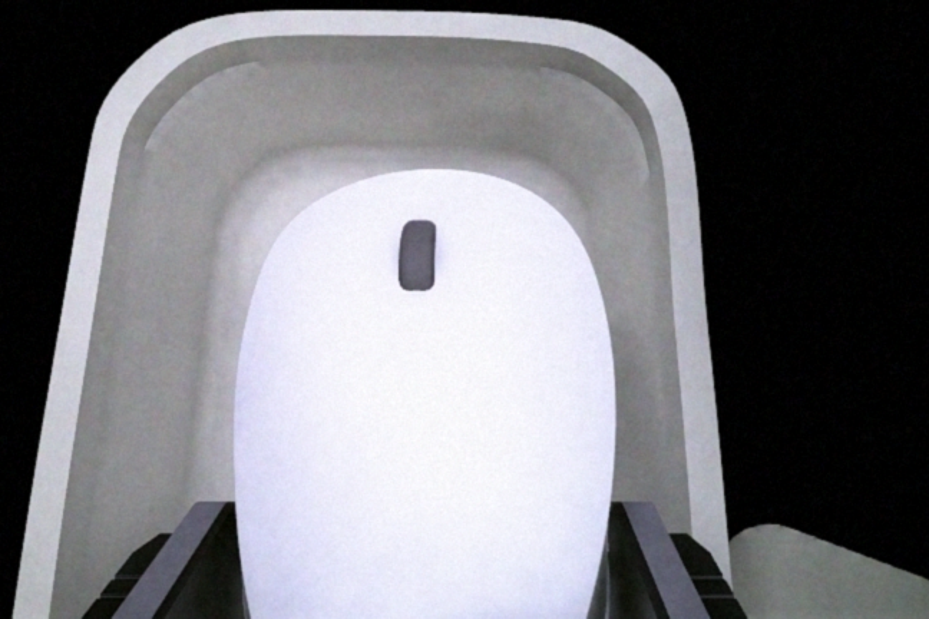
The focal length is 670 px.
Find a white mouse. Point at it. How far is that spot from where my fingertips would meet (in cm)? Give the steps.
Where the fingertips would meet: at (425, 554), depth ≈ 11.3 cm
White mouse: at (420, 472), depth ≈ 8.8 cm
Ahead = object depth - fingertip depth = 8.8 - 11.3 = -2.5 cm
Right of the fingertips ≈ 0.1 cm
Down from the fingertips ≈ -2.0 cm
Straight-line distance = sqrt(ahead^2 + right^2 + down^2) = sqrt((-2.5)^2 + 0.1^2 + (-2.0)^2) = 3.2 cm
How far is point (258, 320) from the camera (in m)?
0.109
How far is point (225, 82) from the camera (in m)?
0.151
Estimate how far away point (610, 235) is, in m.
0.159
